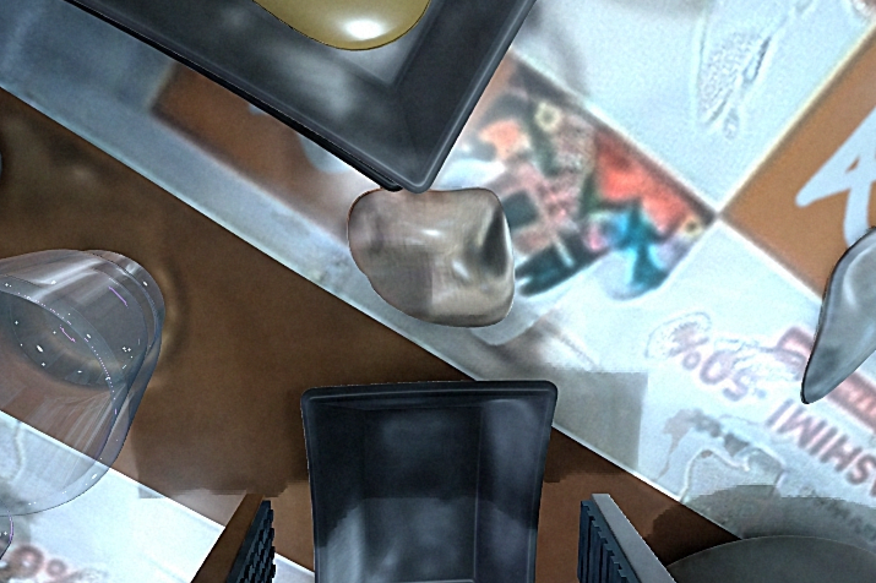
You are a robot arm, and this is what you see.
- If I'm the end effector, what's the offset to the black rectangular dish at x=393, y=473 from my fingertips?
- To get to the black rectangular dish at x=393, y=473: 0.4 inches to the left, 0.2 inches up and 0.5 inches forward.
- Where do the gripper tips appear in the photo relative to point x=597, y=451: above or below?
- In the photo, the gripper tips are below point x=597, y=451.
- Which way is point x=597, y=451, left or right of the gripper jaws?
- Right, no doubt.
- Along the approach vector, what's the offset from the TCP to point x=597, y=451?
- 1.0 inches or so.
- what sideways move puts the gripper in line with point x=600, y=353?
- From here, 2.2 inches to the right.
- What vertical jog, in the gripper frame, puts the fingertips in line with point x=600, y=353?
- That's 1.6 inches up, gripper frame.
